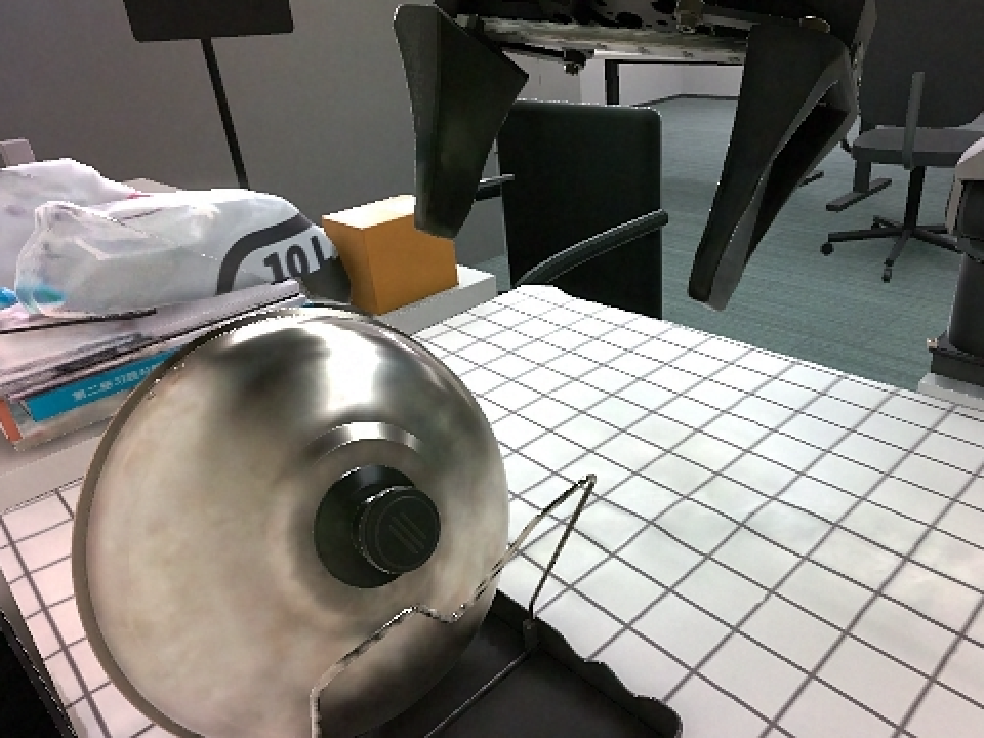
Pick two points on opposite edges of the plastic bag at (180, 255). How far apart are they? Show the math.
Real size ≈ 10.9 cm
Opposite edges: (178, 192), (183, 302)
Apparent size = sqrt((183 - 178)^2 + (302 - 192)^2) = 110 px
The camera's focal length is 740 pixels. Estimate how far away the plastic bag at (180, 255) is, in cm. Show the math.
Distance = focal length * real size / apparent size = 740 * 10.9 / 110 = 73.3 cm
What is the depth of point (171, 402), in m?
0.306
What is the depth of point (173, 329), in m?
0.704
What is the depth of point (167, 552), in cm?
28.8
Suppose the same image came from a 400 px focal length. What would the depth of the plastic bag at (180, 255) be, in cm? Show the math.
Distance = focal length * real size / apparent size = 400 * 10.9 / 110 = 39.6 cm
